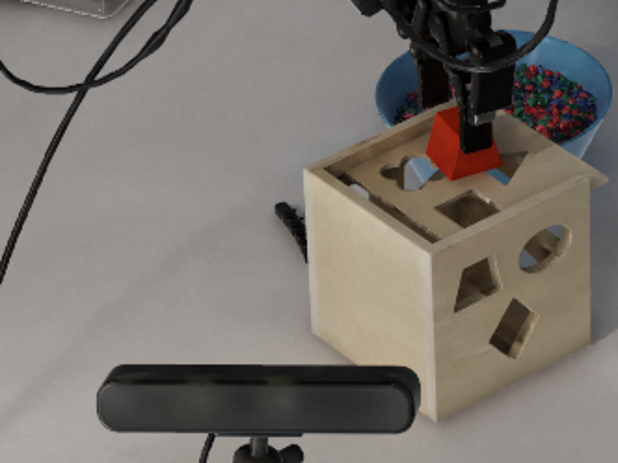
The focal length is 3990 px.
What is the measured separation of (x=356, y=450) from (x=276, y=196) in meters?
0.317

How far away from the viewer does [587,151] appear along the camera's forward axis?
9.855 ft

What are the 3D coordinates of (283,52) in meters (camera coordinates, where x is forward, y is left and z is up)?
(3.138, 0.020, 0.141)

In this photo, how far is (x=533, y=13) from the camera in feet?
10.396

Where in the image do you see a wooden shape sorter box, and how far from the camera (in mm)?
(380, 266), 2714 mm

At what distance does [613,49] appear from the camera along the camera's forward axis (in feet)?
10.237

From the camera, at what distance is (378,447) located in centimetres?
271.8

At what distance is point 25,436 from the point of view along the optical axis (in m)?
2.746

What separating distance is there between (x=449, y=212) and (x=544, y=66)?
0.217 m

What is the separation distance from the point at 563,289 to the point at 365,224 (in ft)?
0.497

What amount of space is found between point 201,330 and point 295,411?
697mm

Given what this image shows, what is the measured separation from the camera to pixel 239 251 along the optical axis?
2916 mm

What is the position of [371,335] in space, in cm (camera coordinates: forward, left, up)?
(276.1, -4.3, -7.2)

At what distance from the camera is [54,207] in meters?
2.975

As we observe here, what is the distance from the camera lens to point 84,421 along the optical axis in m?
2.757
